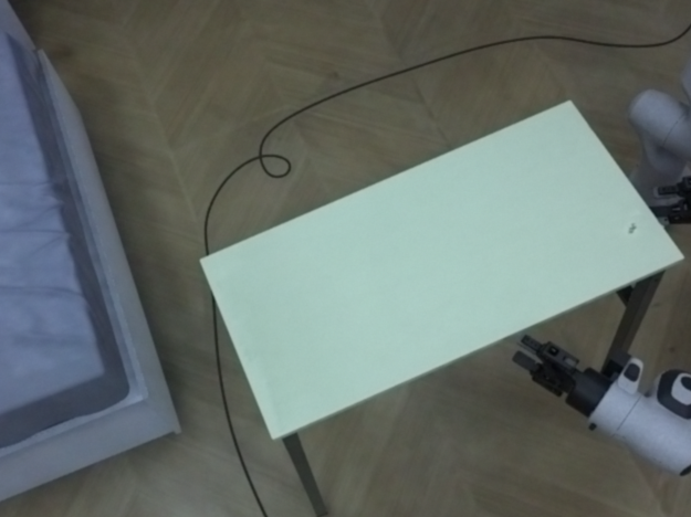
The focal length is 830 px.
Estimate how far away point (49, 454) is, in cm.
211.3
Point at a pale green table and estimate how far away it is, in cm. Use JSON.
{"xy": [443, 288], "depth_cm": 151.1}
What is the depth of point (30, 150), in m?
2.149
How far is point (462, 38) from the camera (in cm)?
270.4
